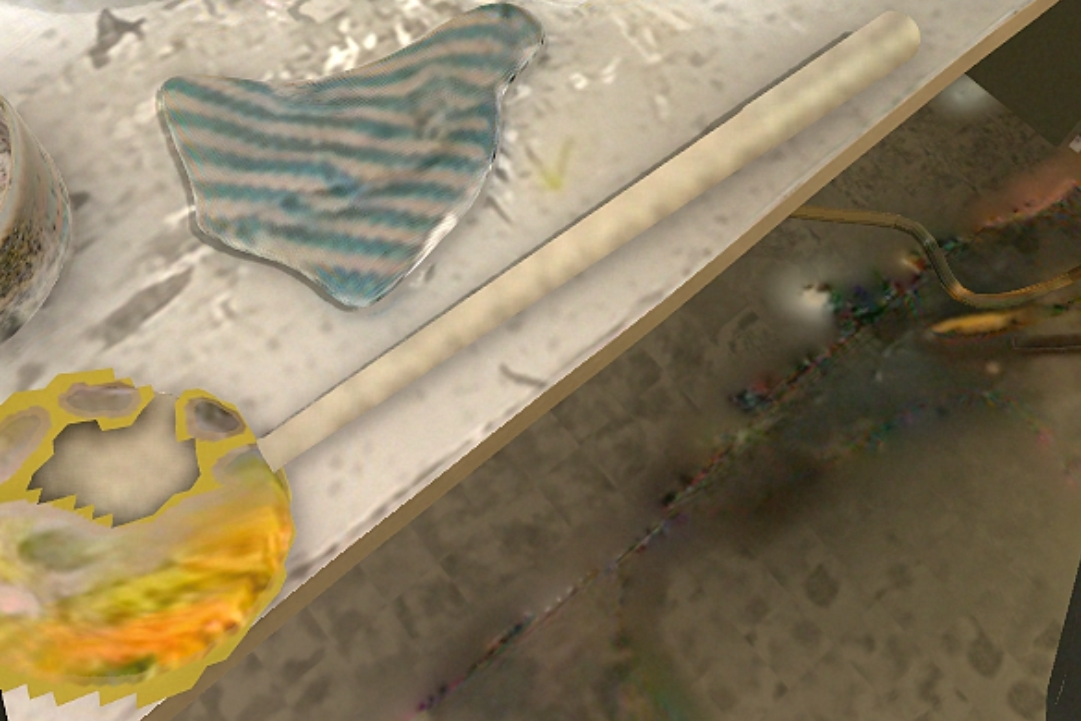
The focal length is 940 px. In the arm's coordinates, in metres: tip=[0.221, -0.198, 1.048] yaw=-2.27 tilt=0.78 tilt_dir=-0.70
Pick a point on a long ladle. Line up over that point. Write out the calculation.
Long ladle: at (108, 540)
Going straight down, the gripper lands at: (585, 699)
Error right in the image: about -0.186 m
Error up in the image: about 0.054 m
Image right, in the arm's axes = (cos(yaw), sin(yaw)) = (cos(-2.27), sin(-2.27)) = (-0.644, -0.765)
Image up, in the arm's axes = (-sin(yaw), cos(yaw)) = (0.765, -0.644)
Move = error right * image right + error up * image up = -0.186 * (-0.644, -0.765) + 0.054 * (0.765, -0.644) = (0.161, 0.108) m
New position = tip + move = (0.221, -0.198) + (0.161, 0.108) = (0.382, -0.090) m
Length of the move = sqrt(0.161^2 + 0.108^2) = 0.194 m
Already lined up (within 0.02 m)? 0.194 >= 0.02, so no
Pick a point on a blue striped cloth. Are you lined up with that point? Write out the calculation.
Blue striped cloth: at (385, 171)
Going straight down, the gripper lands at: (585, 699)
Error right in the image: about -0.091 m
Error up in the image: about 0.224 m
Image right, in the arm's axes = (cos(yaw), sin(yaw)) = (cos(-2.27), sin(-2.27)) = (-0.644, -0.765)
Image up, in the arm's axes = (-sin(yaw), cos(yaw)) = (0.765, -0.644)
Move = error right * image right + error up * image up = -0.091 * (-0.644, -0.765) + 0.224 * (0.765, -0.644) = (0.230, -0.075) m
New position = tip + move = (0.221, -0.198) + (0.230, -0.075) = (0.451, -0.273) m
Length of the move = sqrt(0.230^2 + (-0.075)^2) = 0.242 m
Lined up (within 0.02 m)? 0.242 >= 0.02, so no
